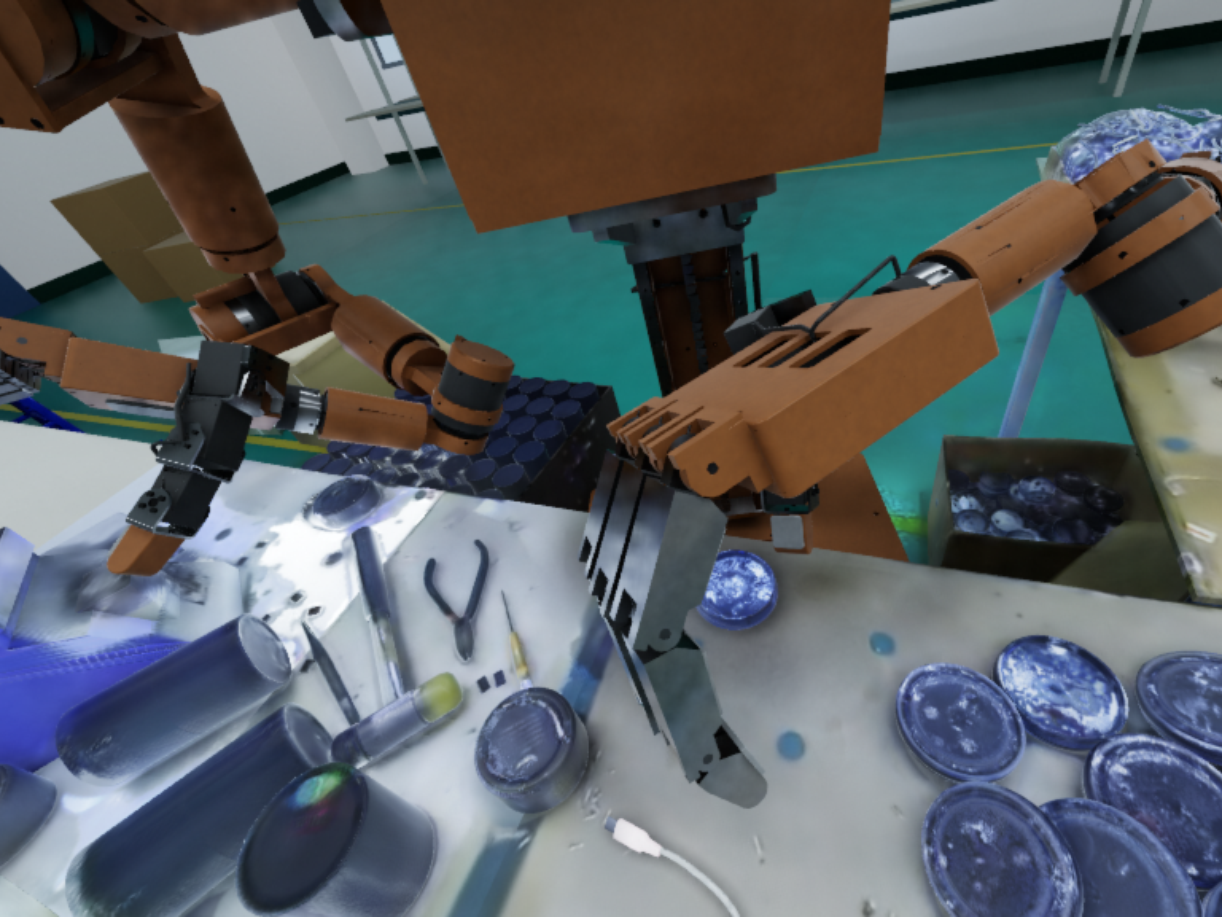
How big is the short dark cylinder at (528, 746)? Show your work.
Physical span ≈ 7.0 cm
Opposite edges: (492, 710), (572, 790)
Span in the image = √((572 - 492)² + (790 - 710)²) = 113 px
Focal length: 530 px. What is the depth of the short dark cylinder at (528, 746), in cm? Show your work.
Distance = focal length × physical span / span in the image = 530 × 7.0 / 113 = 32.8 cm
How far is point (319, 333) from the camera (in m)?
0.646
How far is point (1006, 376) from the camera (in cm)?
166.7
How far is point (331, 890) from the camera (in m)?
0.251
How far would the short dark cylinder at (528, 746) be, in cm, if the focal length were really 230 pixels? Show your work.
Distance = focal length × physical span / span in the image = 230 × 7.0 / 113 = 14.2 cm
